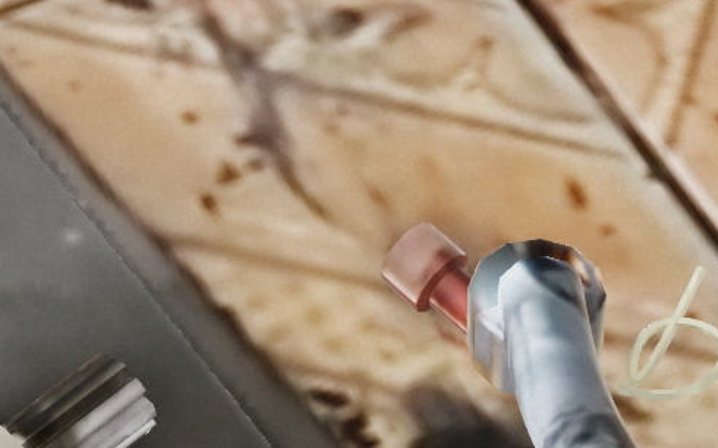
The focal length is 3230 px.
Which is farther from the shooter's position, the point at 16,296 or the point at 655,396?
the point at 16,296

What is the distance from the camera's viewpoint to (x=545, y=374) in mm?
483

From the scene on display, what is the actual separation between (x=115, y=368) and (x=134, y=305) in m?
0.053

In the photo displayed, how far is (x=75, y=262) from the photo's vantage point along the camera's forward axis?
0.609 meters

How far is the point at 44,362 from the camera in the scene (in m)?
0.594

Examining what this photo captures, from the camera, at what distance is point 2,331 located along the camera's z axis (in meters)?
0.598

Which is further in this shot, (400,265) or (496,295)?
(400,265)

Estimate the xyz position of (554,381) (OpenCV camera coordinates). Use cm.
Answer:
(2.9, 2.3, 48.1)

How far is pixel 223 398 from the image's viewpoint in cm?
59.0

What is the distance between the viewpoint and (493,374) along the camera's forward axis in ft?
1.686

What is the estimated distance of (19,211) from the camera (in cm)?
61.6

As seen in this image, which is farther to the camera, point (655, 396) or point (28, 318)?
point (28, 318)

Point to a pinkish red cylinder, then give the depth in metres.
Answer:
(422, 265), 0.596 metres

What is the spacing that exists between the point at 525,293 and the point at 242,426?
4.02 inches

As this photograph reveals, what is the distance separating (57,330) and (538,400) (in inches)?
5.69

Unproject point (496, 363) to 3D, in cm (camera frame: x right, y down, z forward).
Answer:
(2.2, 2.2, 51.1)

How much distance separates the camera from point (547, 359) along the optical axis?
48.5 cm
